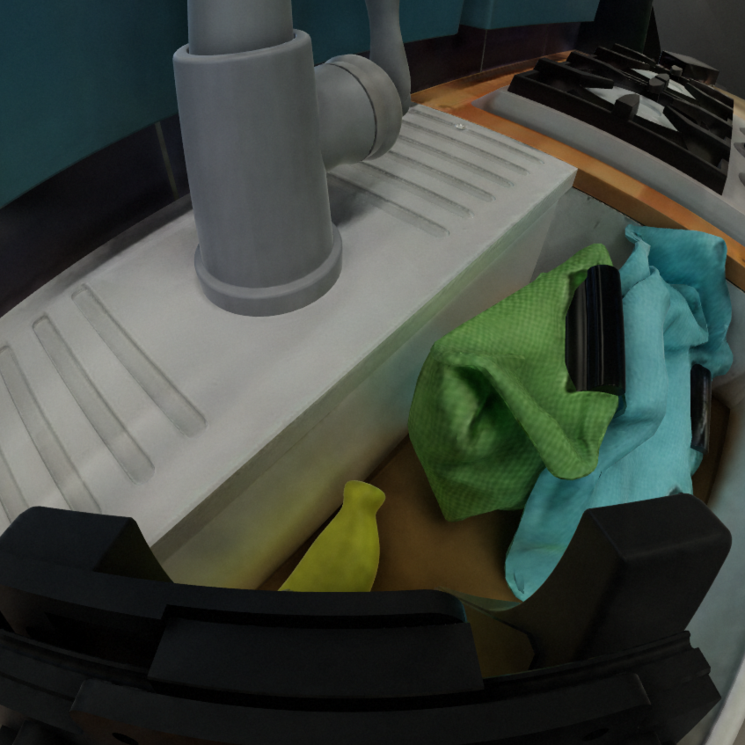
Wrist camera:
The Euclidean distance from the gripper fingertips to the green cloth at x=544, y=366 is 10.3 cm.
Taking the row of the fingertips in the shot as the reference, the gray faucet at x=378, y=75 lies above it.
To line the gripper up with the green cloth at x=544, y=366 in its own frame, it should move 6.2 cm right and 7.7 cm up.
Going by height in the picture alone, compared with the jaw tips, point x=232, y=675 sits lower.
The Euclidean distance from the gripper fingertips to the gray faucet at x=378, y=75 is 17.1 cm.
